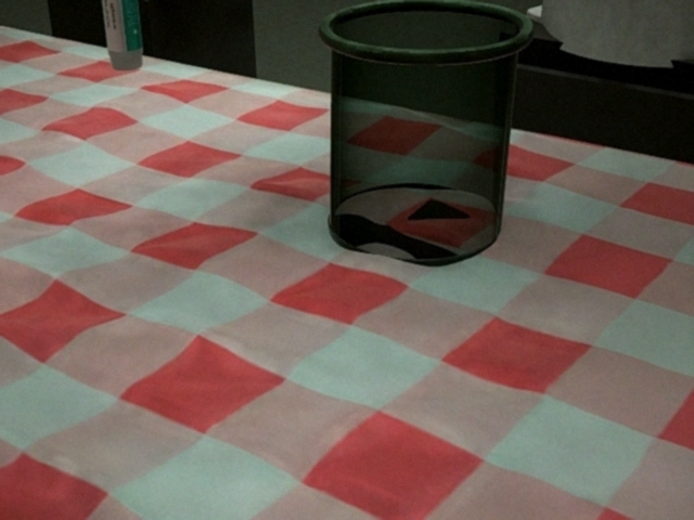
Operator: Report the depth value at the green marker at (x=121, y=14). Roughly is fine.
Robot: 46 cm
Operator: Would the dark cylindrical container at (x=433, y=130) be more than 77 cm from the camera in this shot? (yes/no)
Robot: no
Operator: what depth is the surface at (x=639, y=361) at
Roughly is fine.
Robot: 36 cm
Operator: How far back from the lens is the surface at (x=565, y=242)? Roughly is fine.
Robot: 44 cm
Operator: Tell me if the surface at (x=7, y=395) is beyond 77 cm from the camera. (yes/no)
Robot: no
